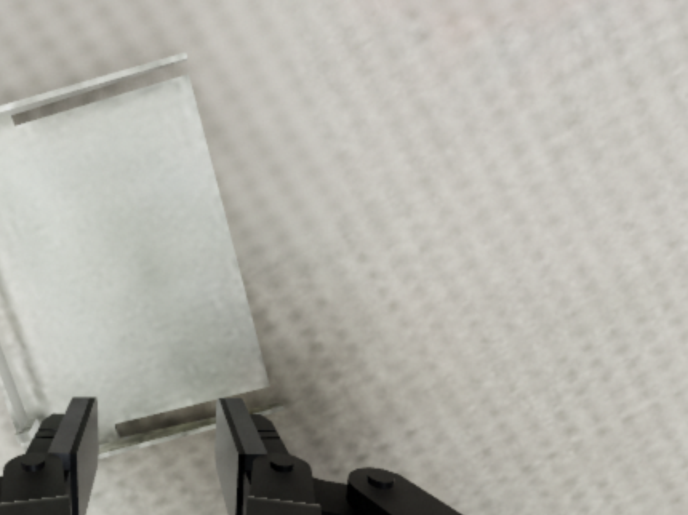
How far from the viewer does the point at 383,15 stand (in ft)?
0.72

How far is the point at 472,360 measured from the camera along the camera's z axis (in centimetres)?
25.0

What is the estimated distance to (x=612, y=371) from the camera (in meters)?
0.27

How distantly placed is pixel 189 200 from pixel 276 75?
2.15 inches

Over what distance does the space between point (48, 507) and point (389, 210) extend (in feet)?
0.58

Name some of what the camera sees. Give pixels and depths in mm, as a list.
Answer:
- rectangular slab [112,218]: 191 mm

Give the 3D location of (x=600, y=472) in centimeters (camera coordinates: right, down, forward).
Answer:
(10.2, 9.7, 27.7)

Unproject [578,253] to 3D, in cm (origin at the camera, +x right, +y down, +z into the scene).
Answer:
(8.2, 0.1, 25.8)

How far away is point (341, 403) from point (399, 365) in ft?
0.09

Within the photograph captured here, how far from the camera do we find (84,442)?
0.11 meters

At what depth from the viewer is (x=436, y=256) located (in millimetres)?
238

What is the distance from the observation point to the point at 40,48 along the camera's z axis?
17.8 cm

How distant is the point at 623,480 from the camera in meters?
0.28

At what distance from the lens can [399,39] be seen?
0.730ft
